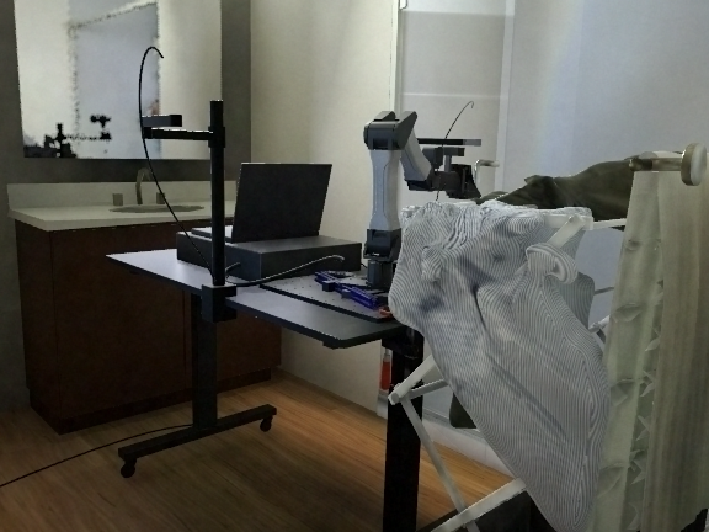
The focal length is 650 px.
How far is the striped cloth at pixel [512, 342] from me, looking through this camera in meters? Return JSON.
=> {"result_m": 0.92}
distance from the striped cloth at pixel [512, 342] to the laptop at pixel [304, 191] in meters? Return JSON.
=> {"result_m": 1.20}
Is the white rack at pixel [468, 517] nearer to the camera than pixel [363, 230], or the other way round? Return JSON.
=> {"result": "white rack at pixel [468, 517]"}
From the camera's point of view, which is nearer: the laptop at pixel [304, 191] or pixel [5, 230]? Return JSON.
=> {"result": "laptop at pixel [304, 191]"}
How far is pixel [364, 387] from me, looking through this camera in meters? Return JSON.
=> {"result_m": 2.86}
Is pixel [201, 371] nearer to the camera than pixel [132, 184], or the other way round? Return JSON.
=> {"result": "pixel [201, 371]"}
I'd like to know the distance between the white rack at pixel [468, 517] and pixel [363, 230]. Answer in meters. Return JSON.
=> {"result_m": 1.79}
Let me know the depth of pixel [89, 415]. Answer in meters. Return JSON.
=> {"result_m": 2.61}
